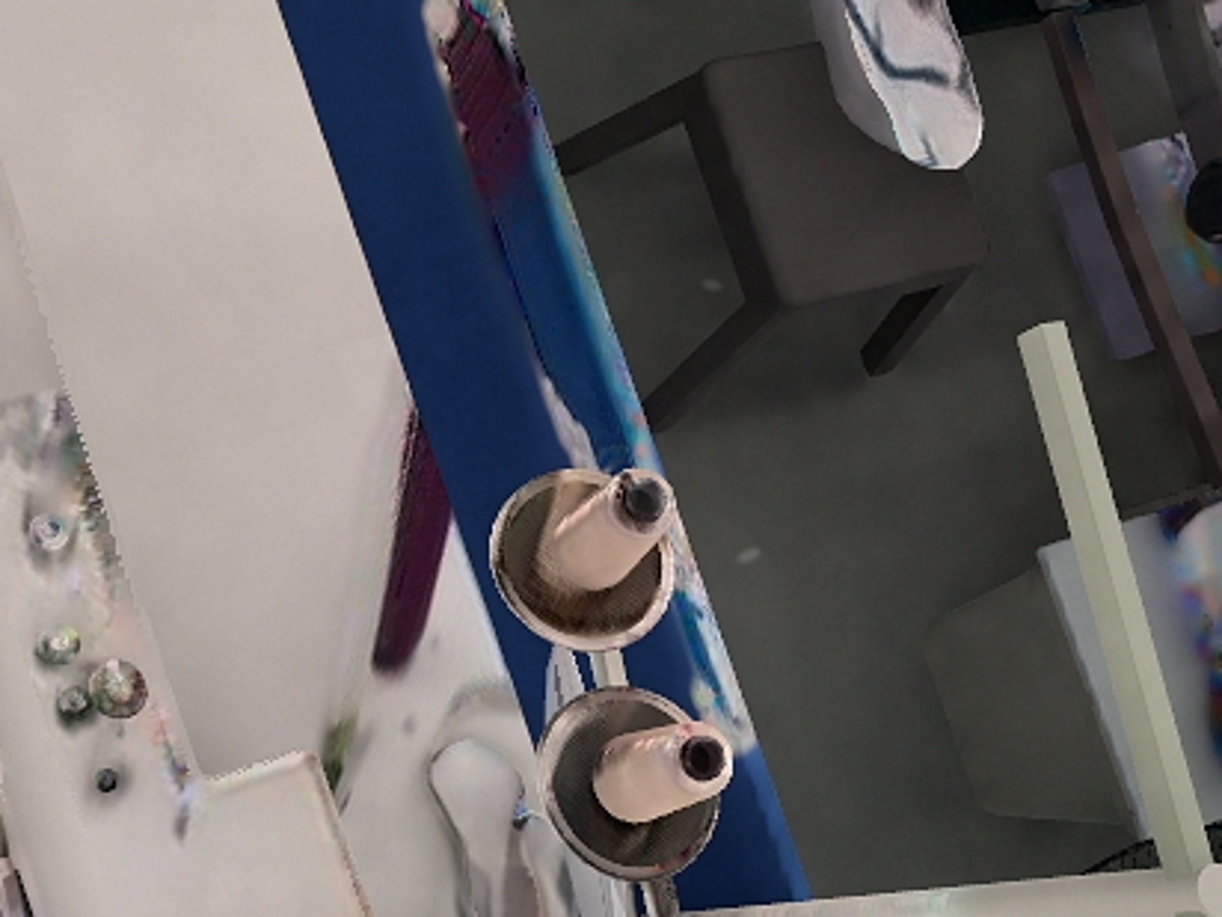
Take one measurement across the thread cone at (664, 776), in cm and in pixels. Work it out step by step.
Real size ≈ 4.7 cm
Edge pixels: (647, 730), (677, 809)
Size in the image = √((677 − 647)² + (809 − 730)²) = 85 px
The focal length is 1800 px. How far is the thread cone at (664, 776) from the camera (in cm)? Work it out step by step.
Depth = focal length × real size ÷ size in the image = 1800 × 4.7 ÷ 85 = 99.5 cm
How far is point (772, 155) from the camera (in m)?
1.999
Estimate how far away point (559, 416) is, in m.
1.462
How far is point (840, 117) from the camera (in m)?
2.044
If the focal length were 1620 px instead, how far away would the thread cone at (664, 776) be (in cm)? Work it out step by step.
Depth = focal length × real size ÷ size in the image = 1620 × 4.7 ÷ 85 = 89.6 cm
